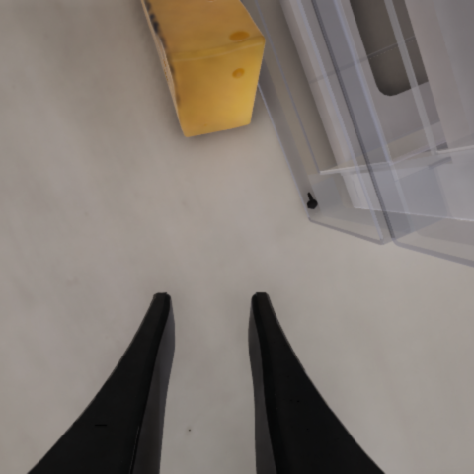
What's the remaining forward stroke to the yellow sponge near <227, 55>, in centimeters? No need to be exact. approx. 4 cm
How far is the point at <158, 241> displaced sideways from the gripper fingers, in centimeters? No need to be exact. left 3 cm
Fingertips: closer than 20 cm to the point at <331, 374>? yes
